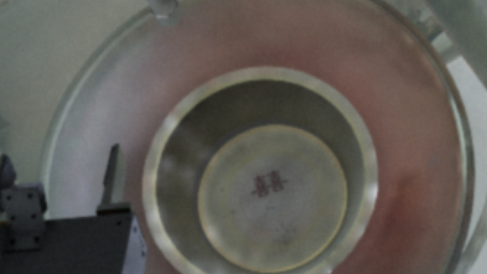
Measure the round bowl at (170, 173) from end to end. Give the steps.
Real size ~ 22.7 cm
Opposite edges: (174, 267), (344, 98)
Apparent size = sqrt((344 - 174)**2 + (267 - 98)**2) = 240 px
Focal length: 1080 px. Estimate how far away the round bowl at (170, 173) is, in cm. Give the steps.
Distance from the camera = focal length * real size / apparent size = 1080 * 22.7 / 240 = 102.2 cm
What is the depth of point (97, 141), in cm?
107.2
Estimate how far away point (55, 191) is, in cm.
102.4
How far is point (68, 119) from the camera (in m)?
1.05
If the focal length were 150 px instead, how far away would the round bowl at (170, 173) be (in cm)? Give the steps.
Distance from the camera = focal length * real size / apparent size = 150 * 22.7 / 240 = 14.2 cm
